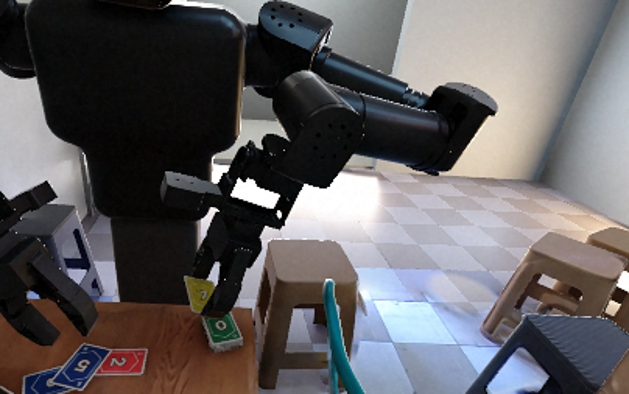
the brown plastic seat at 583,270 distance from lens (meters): 1.63
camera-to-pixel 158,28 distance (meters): 0.54
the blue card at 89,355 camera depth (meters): 0.53
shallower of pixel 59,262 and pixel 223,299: pixel 223,299
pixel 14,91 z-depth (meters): 1.48
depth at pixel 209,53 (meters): 0.57
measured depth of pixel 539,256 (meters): 1.71
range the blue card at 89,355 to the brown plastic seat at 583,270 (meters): 1.74
